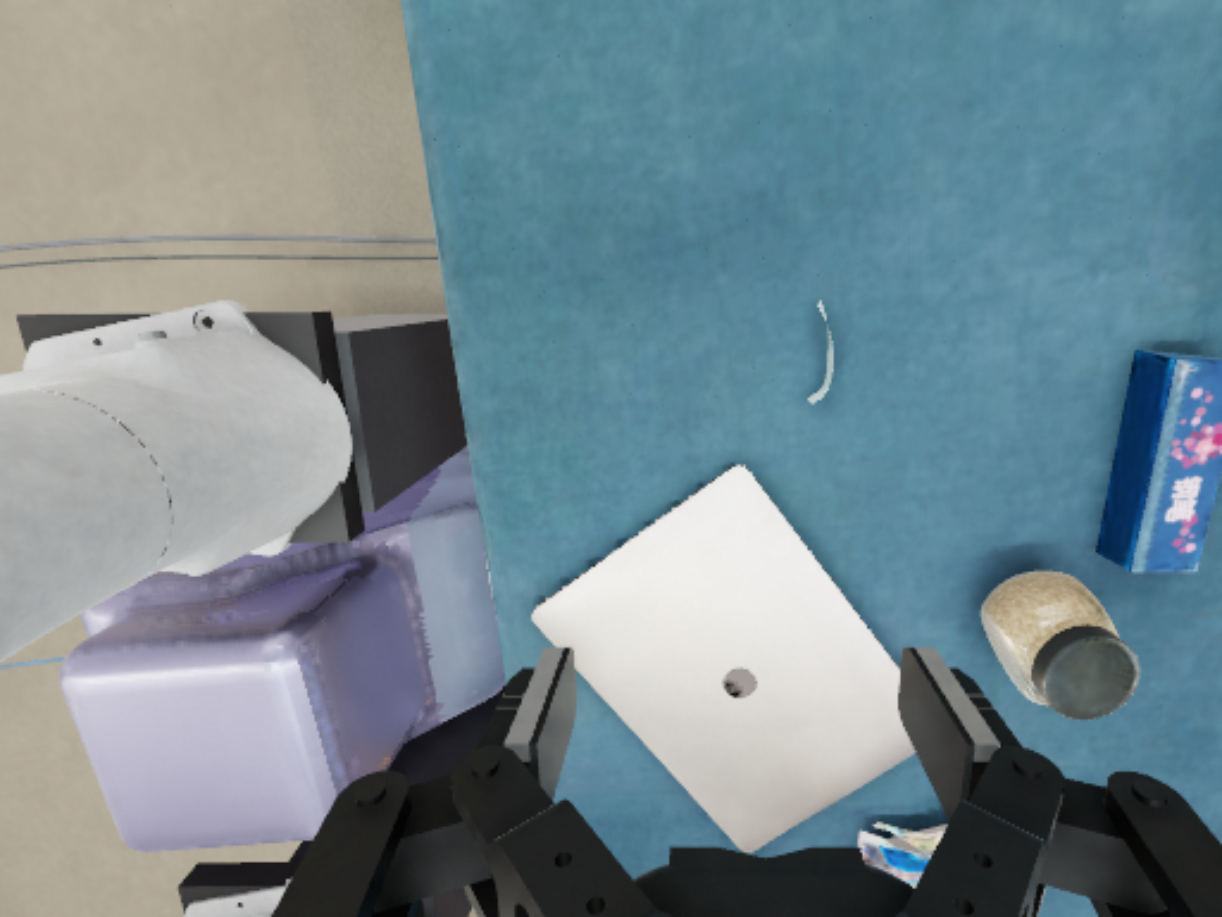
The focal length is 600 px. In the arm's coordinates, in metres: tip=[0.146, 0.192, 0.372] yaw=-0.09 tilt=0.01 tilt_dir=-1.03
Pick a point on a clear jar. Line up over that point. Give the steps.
Clear jar: pixel (1027, 606)
Going straight down, the gripper lands at: (705, 422)
Offset right in the image ~ 0.230 m
Offset up in the image ~ -0.121 m
Image right, in the arm's axes = (cos(yaw), sin(yaw)) = (cos(-0.09), sin(-0.09)) = (0.996, -0.090)
Image up, in the arm's axes = (-sin(yaw), cos(yaw)) = (0.090, 0.996)
Move = offset right * image right + offset up * image up = 0.230 * (0.996, -0.090) + (-0.121) * (0.090, 0.996) = (0.218, -0.141) m
Target = tip + move = (0.146, 0.192) + (0.218, -0.141) = (0.364, 0.051) m
Length of the move = sqrt(0.218**2 + (-0.141)**2) = 0.260 m
Lined up before the move (within 0.02 m)? 0.260 >= 0.02, so no
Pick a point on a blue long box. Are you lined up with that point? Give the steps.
Blue long box: pixel (1163, 387)
Going straight down, the gripper lands at: (705, 422)
Offset right in the image ~ 0.320 m
Offset up in the image ~ 0.033 m
Image right, in the arm's axes = (cos(yaw), sin(yaw)) = (cos(-0.09), sin(-0.09)) = (0.996, -0.090)
Image up, in the arm's axes = (-sin(yaw), cos(yaw)) = (0.090, 0.996)
Move = offset right * image right + offset up * image up = 0.320 * (0.996, -0.090) + 0.033 * (0.090, 0.996) = (0.322, 0.004) m
Target = tip + move = (0.146, 0.192) + (0.322, 0.004) = (0.468, 0.196) m
Length of the move = sqrt(0.322**2 + 0.004**2) = 0.322 m
Lined up (within 0.02 m)? 0.322 >= 0.02, so no
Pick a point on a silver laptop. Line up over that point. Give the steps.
Silver laptop: pixel (796, 656)
Going straight down, the gripper lands at: (705, 422)
Offset right in the image ~ 0.077 m
Offset up in the image ~ -0.193 m
Image right, in the arm's axes = (cos(yaw), sin(yaw)) = (cos(-0.09), sin(-0.09)) = (0.996, -0.090)
Image up, in the arm's axes = (-sin(yaw), cos(yaw)) = (0.090, 0.996)
Move = offset right * image right + offset up * image up = 0.077 * (0.996, -0.090) + (-0.193) * (0.090, 0.996) = (0.059, -0.199) m
Target = tip + move = (0.146, 0.192) + (0.059, -0.199) = (0.205, -0.007) m
Length of the move = sqrt(0.059**2 + (-0.199)**2) = 0.208 m
Lined up before the move (within 0.02 m)? 0.208 >= 0.02, so no
